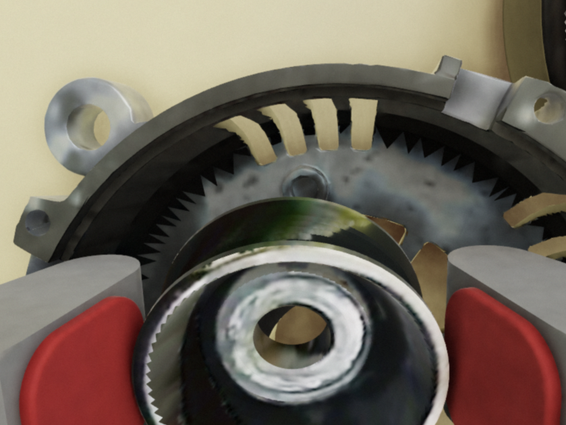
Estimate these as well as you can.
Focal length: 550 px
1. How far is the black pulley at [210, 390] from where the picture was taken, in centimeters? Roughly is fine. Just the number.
13
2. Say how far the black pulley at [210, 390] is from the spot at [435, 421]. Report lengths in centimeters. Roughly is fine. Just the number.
5
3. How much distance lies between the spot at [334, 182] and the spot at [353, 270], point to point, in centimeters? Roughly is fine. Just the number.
5
